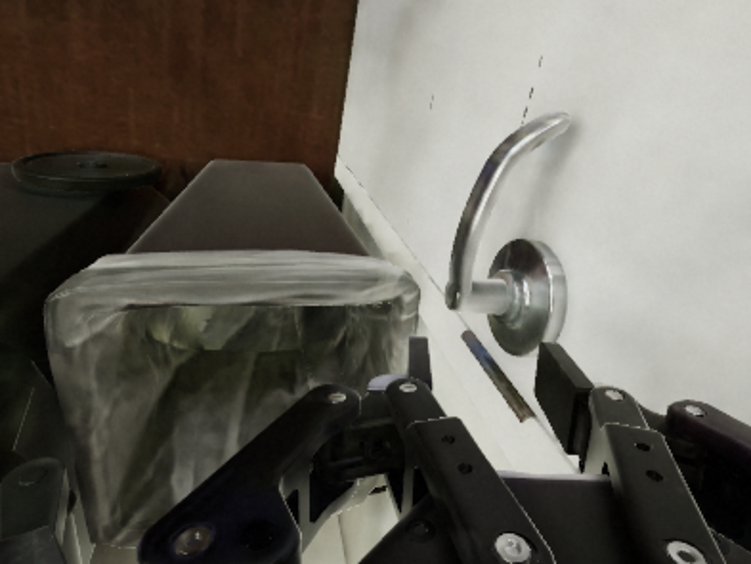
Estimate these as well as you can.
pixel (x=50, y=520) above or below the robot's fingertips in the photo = below
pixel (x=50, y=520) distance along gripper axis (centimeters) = 6.9
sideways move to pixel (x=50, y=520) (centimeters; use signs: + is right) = -23.6
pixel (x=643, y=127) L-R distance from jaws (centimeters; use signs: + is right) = 10.4
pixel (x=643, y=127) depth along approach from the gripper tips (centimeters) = 10.2
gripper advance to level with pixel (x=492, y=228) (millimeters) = 235
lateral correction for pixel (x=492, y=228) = right
